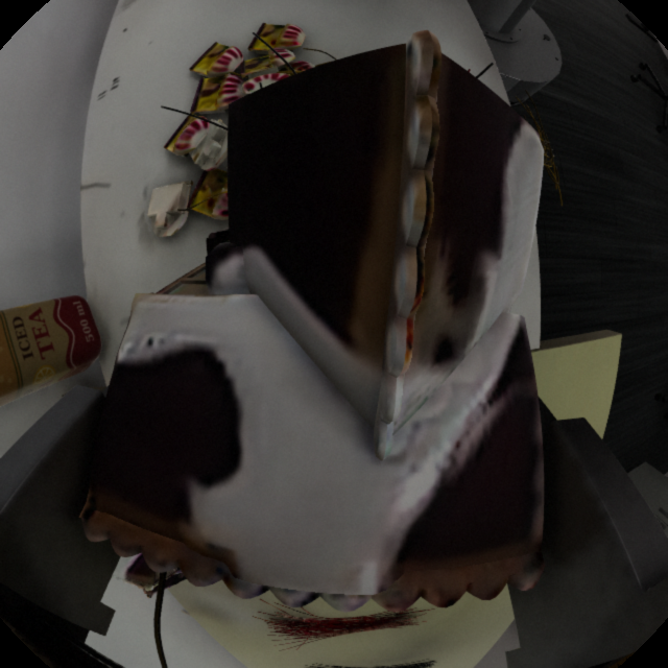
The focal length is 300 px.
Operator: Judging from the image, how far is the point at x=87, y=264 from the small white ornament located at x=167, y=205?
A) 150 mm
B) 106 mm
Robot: B
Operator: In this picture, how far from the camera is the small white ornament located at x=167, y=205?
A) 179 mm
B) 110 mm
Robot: A
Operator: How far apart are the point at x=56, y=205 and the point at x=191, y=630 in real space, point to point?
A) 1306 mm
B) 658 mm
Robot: B
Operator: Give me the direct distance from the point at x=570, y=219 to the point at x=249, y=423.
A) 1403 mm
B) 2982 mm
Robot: A
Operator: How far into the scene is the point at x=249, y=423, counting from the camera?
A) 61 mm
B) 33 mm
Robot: B
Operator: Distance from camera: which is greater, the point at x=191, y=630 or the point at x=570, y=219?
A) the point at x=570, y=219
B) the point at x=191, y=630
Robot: A
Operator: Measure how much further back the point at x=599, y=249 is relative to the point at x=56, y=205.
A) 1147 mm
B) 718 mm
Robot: B
